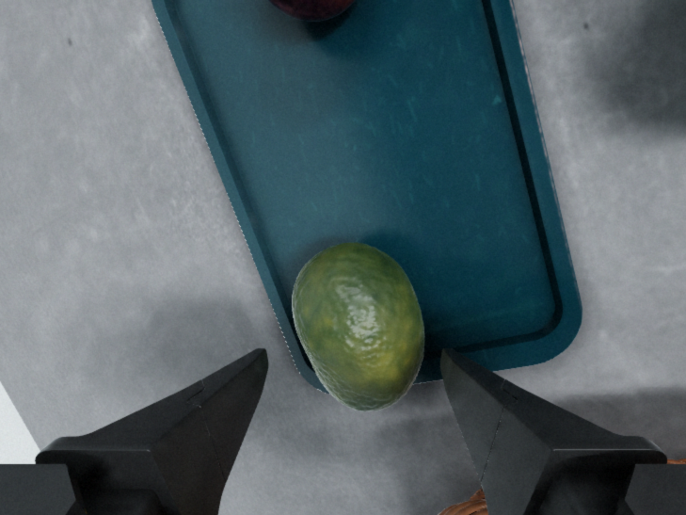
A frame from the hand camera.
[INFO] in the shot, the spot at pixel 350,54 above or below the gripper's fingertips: above
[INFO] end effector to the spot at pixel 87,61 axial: 150 millimetres
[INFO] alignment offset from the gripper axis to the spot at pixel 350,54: left 2 millimetres / up 118 millimetres
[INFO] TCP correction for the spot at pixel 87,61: left 174 millimetres / up 120 millimetres
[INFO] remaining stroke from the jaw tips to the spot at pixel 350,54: 85 millimetres
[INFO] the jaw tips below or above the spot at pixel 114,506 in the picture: above
